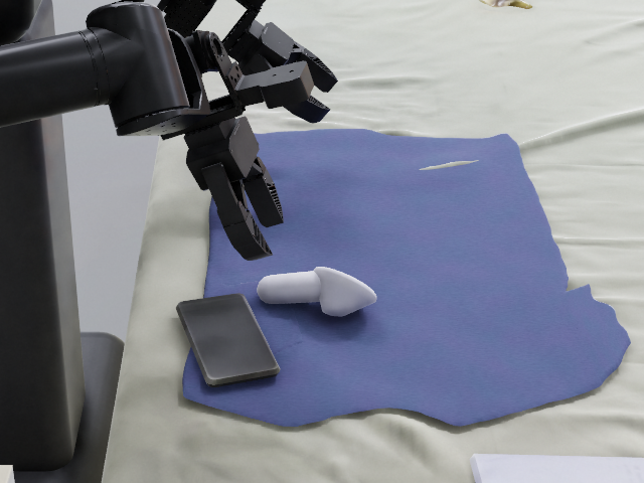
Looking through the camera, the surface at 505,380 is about 1.3 metres away.
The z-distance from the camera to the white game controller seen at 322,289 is 1.4 metres.
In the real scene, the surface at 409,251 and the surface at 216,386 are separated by 0.4 metres, point to point.
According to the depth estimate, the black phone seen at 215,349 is 1.3 metres from the camera.
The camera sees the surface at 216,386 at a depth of 1.3 metres.
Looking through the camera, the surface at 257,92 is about 1.3 metres away.
